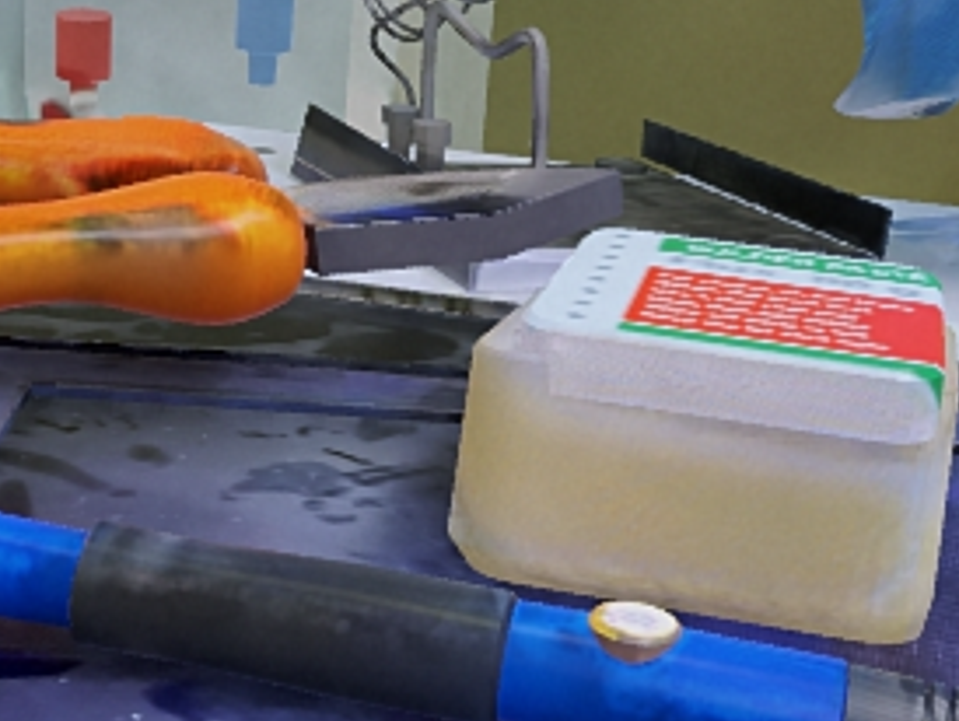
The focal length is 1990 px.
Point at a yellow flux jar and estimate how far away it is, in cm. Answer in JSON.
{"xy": [551, 512], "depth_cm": 23.2}
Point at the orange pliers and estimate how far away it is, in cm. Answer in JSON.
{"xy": [117, 204], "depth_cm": 27.5}
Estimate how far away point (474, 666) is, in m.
0.196
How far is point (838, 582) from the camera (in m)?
0.225
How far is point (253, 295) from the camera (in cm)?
28.1
